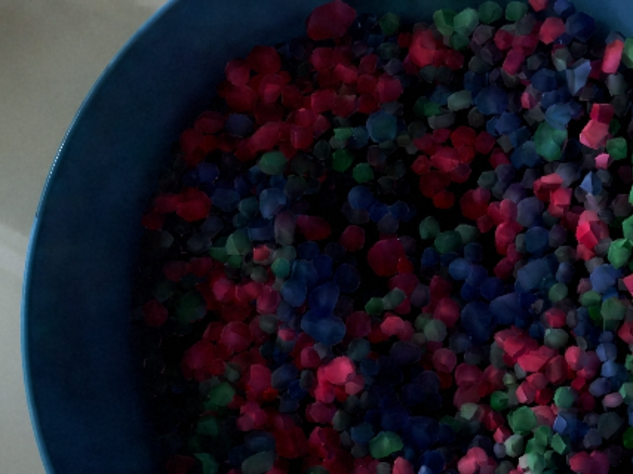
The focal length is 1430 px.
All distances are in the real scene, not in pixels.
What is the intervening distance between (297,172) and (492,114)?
0.158 feet

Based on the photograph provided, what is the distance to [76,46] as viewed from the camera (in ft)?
1.291

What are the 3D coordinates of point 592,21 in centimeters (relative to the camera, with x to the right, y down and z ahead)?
(6.1, -4.8, 31.7)

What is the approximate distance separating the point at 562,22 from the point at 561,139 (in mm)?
26

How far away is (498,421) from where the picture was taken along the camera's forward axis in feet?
1.057

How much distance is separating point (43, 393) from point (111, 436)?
21 mm

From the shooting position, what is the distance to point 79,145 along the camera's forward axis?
31.7 centimetres

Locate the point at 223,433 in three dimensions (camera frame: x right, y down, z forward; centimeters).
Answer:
(-2.2, 4.5, 33.0)

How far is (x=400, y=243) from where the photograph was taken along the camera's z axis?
0.335 m

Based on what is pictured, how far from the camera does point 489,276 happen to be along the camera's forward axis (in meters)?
0.337

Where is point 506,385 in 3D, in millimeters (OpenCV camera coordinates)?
(43, 34, 327)

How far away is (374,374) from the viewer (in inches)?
12.84

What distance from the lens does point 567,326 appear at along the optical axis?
32.7 cm

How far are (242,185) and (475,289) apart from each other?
0.059 metres

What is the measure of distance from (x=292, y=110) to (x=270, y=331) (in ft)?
0.172

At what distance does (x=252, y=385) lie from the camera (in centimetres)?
32.8

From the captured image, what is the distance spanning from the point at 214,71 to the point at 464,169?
0.063m

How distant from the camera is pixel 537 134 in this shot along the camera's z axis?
32.7cm
